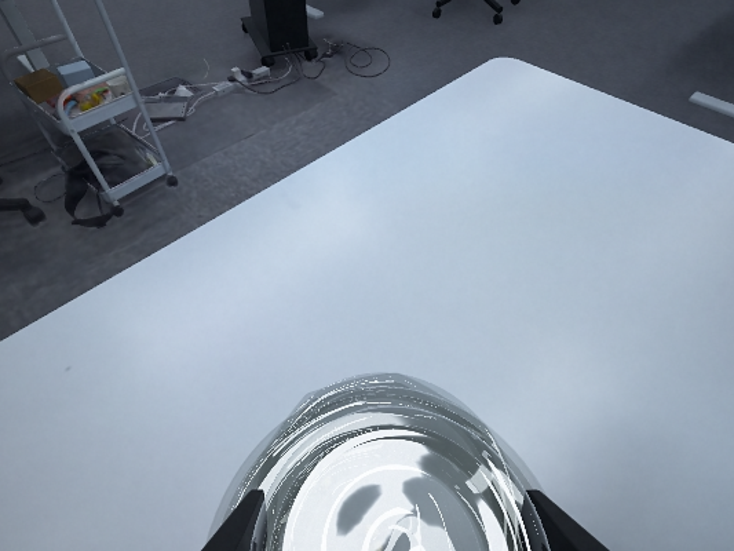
Query: Distance of the spot at pixel [661, 423] from the lens (cm)? Answer in JSON.
Result: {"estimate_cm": 31.3}
Query: What's the camera's distance to the spot at pixel [92, 493] (cm)? Answer in JSON.
Result: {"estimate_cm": 26.8}
Query: The spot at pixel [299, 292] closer than 30 centimeters to the lens? Answer in JSON.
Result: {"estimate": false}
Query: how much deeper in the frame is the spot at pixel [581, 196] than the spot at pixel [69, 486]
Answer in cm. Answer in JSON.
Result: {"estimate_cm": 19.9}
